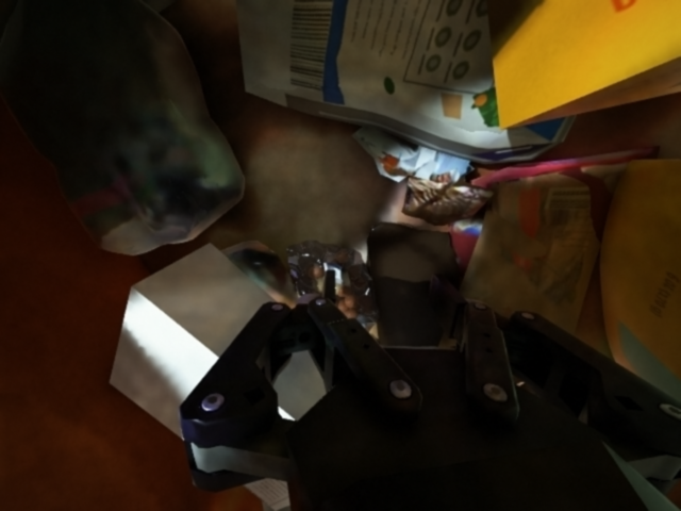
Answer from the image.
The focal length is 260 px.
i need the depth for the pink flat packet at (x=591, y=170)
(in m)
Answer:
I'd estimate 0.151 metres.
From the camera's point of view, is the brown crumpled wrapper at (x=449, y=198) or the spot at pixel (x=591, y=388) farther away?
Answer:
Probably the brown crumpled wrapper at (x=449, y=198).
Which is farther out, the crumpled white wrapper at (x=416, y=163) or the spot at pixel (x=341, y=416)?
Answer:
I'd go with the crumpled white wrapper at (x=416, y=163).
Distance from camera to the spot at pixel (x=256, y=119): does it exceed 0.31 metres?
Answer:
no
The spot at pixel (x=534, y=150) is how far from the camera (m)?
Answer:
0.127 metres from the camera.
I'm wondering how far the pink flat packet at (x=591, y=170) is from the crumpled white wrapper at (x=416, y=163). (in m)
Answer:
Around 0.102 metres, point to point.
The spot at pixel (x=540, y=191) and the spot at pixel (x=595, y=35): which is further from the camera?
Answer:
My answer is the spot at pixel (x=540, y=191).
